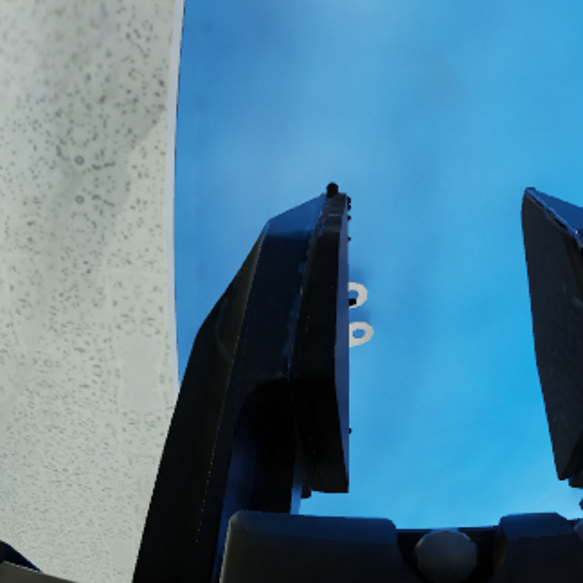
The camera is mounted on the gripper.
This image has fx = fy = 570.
Camera-to-point (261,506) range? ~58 millimetres
the depth at point (211,358)? ~71 millimetres
Give me the direct distance from point (529,243) to point (274,351). ~55 millimetres
Not the pixel distance, the real one: how far is point (261,506) from point (278,384)? ~13 millimetres
Find the distance between point (274,351) and the camera. ~62 millimetres
